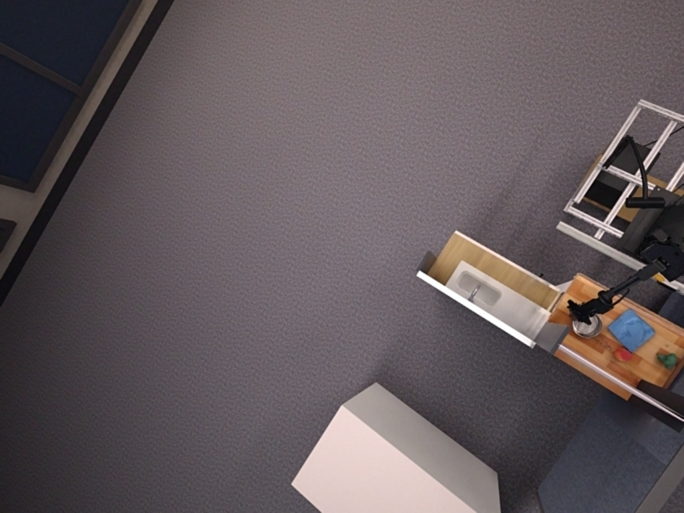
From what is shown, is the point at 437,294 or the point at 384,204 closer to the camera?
the point at 437,294

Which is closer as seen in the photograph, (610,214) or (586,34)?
(610,214)

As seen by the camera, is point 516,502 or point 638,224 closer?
point 638,224

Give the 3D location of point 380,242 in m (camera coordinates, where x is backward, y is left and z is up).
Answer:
(-2.397, -0.215, 0.080)

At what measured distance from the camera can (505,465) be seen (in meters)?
2.067

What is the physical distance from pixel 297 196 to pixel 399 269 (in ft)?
2.534

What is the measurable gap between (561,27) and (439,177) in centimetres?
98.2

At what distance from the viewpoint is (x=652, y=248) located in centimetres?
114.8

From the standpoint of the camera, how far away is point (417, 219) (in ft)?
7.700

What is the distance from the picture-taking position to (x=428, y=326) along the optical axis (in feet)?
7.414

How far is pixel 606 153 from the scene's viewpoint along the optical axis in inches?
61.76

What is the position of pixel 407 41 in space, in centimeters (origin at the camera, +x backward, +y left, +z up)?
(-249.4, -37.9, 125.5)

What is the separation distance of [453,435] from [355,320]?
0.764m

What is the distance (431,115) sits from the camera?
2395mm

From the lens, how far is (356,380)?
2.345 metres

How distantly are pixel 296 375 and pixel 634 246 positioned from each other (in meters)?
1.757

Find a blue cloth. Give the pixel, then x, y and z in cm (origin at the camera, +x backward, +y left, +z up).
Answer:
[630, 322], at (-145.9, -98.2, -22.7)

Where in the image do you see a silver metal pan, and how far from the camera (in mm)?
(596, 327), 1494 mm

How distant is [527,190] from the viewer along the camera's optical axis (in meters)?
2.189
